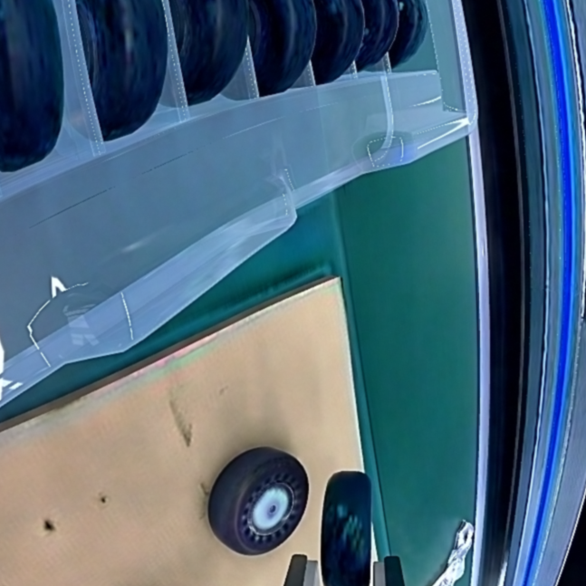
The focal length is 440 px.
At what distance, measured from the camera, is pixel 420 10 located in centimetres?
13.2

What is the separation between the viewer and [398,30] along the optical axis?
0.138 metres

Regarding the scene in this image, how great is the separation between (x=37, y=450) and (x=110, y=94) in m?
0.089

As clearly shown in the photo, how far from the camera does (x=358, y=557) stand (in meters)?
0.108

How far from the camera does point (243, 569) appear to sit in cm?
15.8

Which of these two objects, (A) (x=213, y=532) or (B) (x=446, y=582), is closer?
(A) (x=213, y=532)

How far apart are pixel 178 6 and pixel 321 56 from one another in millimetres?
49

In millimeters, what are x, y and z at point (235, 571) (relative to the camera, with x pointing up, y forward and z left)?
(-114, 154, 28)

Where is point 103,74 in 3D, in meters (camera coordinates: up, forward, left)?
(0.040, 0.071, 0.038)

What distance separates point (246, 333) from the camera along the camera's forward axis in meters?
0.149

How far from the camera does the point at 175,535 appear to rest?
0.437 feet

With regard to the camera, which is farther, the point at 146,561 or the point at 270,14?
the point at 146,561

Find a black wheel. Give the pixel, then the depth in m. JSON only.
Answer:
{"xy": [257, 478], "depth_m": 0.140}

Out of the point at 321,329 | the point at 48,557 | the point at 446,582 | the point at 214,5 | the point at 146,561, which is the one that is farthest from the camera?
the point at 446,582

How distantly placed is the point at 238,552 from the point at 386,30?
0.187m

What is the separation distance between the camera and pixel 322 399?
18.4 cm

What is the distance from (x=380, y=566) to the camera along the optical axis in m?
0.103

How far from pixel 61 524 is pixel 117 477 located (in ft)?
0.078
